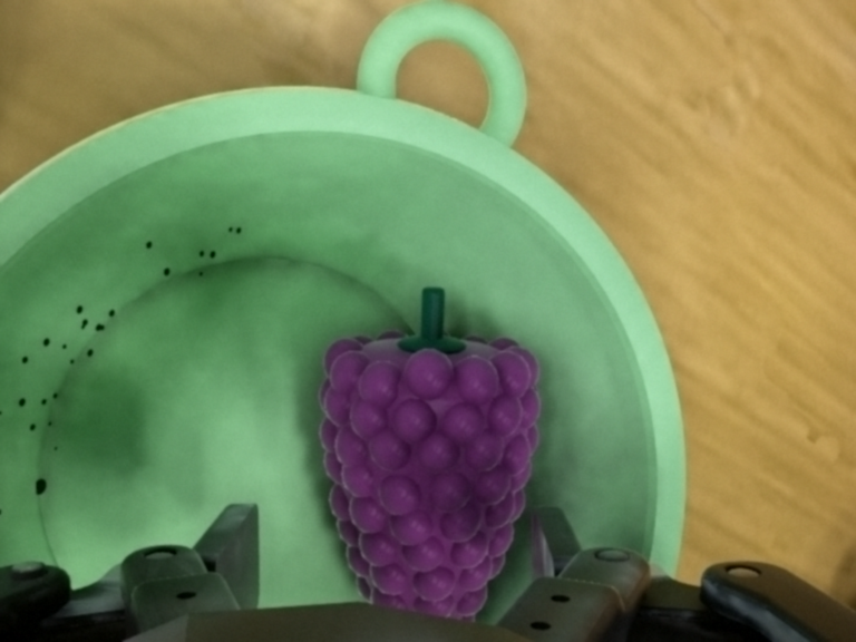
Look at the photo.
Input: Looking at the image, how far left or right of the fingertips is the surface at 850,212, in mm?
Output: Right 137 mm
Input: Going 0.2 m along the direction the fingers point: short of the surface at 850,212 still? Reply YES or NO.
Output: NO
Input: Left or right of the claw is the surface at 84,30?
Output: Left
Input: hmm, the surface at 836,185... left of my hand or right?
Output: Right
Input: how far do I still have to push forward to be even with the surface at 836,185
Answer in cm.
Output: 10 cm
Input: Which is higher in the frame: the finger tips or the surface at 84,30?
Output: The surface at 84,30
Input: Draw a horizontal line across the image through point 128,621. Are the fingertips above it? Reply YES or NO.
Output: YES
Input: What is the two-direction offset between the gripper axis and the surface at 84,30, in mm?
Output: Left 66 mm, up 108 mm
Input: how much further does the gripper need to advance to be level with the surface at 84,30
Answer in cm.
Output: 1 cm
